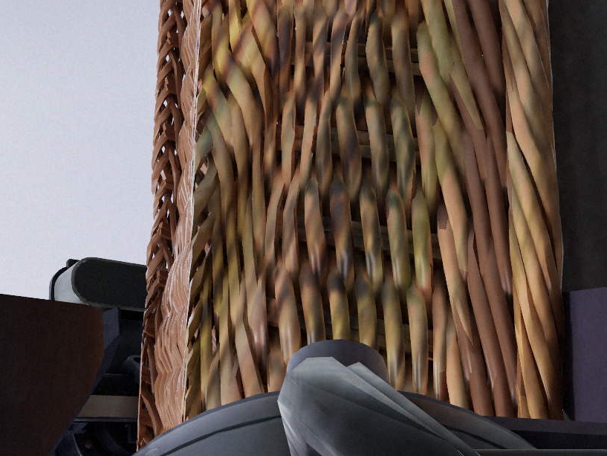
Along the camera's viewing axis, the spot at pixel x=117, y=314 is 286 mm out.
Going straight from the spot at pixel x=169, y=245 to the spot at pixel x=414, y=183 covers 161 mm.
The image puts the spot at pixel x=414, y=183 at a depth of 167 mm.
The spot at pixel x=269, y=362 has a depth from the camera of 165 mm.
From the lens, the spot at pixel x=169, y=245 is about 311 mm away.
